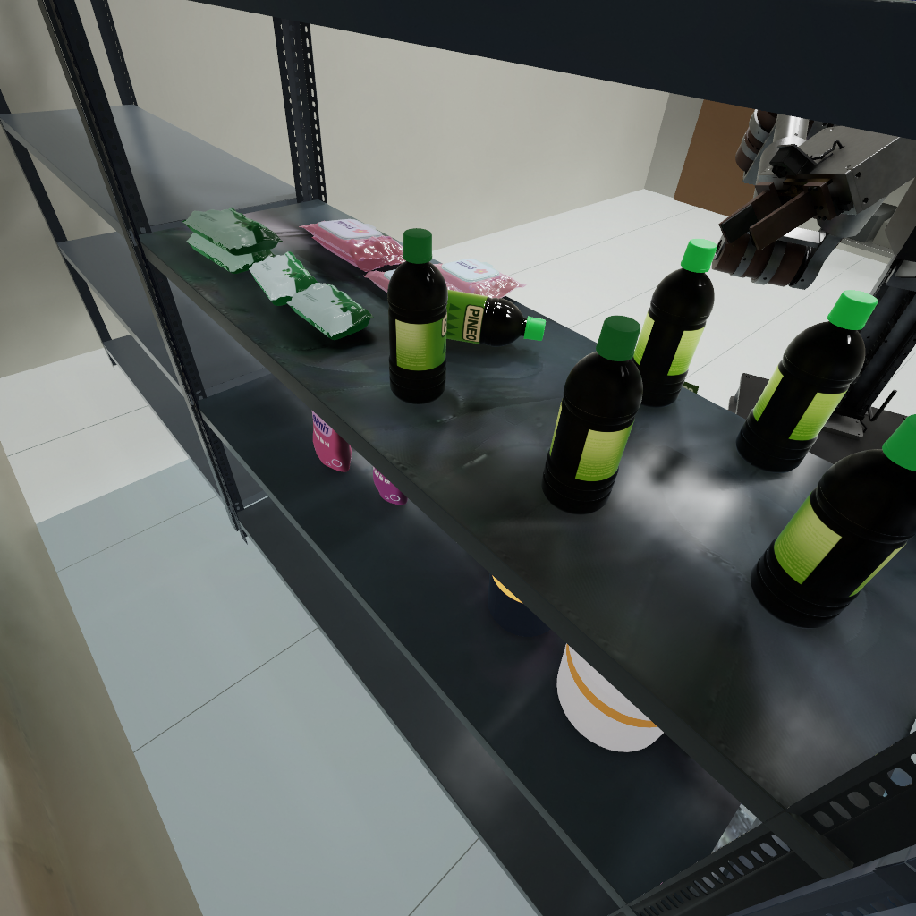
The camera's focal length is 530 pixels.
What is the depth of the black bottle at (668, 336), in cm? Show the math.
Actual size ≈ 6.5 cm
Opposite edges: (642, 326), (696, 348)
Size in pixels = √((696 − 642)² + (348 − 326)²) = 58 px
Distance from the camera = focal length × actual size / size in pixels = 530 × 6.5 / 58 = 59.4 cm
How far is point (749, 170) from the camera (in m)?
1.016
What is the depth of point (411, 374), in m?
0.601
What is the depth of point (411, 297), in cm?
54.1
